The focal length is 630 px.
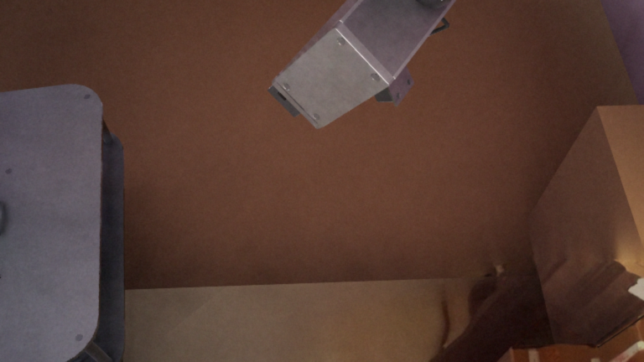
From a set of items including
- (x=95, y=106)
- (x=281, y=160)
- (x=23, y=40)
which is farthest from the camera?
(x=23, y=40)

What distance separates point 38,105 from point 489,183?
1110 mm

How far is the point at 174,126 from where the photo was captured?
69.42 inches

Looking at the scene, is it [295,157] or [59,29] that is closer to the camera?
[295,157]

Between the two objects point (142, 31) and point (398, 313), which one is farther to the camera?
point (142, 31)

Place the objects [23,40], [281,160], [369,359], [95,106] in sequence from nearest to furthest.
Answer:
[95,106] → [369,359] → [281,160] → [23,40]

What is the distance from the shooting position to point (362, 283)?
4.999 ft

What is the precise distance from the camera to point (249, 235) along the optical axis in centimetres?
159.0

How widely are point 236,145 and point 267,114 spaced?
13.4cm

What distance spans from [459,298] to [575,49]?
0.917 metres

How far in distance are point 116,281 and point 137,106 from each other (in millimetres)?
692

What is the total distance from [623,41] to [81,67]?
5.337ft

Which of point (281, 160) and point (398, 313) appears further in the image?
point (281, 160)

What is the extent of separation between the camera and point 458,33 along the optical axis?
1948mm

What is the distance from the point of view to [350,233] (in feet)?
5.231

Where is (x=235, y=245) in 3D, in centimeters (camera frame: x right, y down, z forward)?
(-21.8, 16.1, 157.7)

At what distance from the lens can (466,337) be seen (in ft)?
4.779

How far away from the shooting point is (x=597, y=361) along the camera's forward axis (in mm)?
1233

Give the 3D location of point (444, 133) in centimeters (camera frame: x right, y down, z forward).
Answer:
(34.4, -13.3, 175.4)

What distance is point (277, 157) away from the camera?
1.712m

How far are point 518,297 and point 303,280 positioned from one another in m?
0.521

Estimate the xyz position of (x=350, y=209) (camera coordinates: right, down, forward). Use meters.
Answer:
(0.075, 0.073, 1.630)

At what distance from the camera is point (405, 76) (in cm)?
45.2
